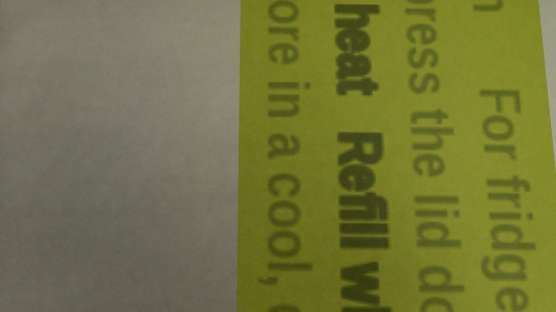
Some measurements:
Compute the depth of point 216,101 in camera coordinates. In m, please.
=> 0.092 m
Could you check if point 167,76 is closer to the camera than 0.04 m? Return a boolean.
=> false
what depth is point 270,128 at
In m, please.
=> 0.091 m
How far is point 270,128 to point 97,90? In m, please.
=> 0.016 m
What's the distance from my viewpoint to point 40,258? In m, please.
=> 0.087 m
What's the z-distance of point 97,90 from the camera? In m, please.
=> 0.092 m
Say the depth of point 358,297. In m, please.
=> 0.086 m
